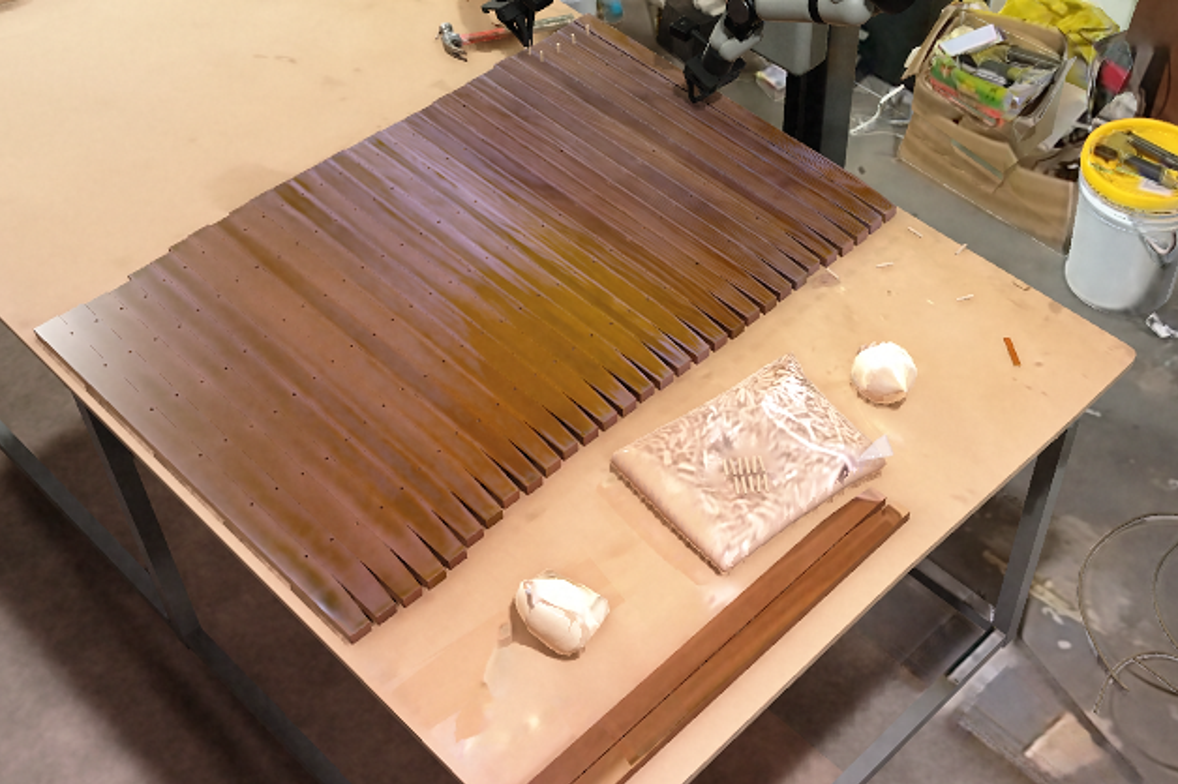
- gripper opening for the white bag located at (x=893, y=362): 0.10 m
- spatial distance the white bag located at (x=893, y=362) to the brown slat located at (x=636, y=299): 0.45 m
- the brown slat located at (x=636, y=299) depth (from camera): 2.56 m
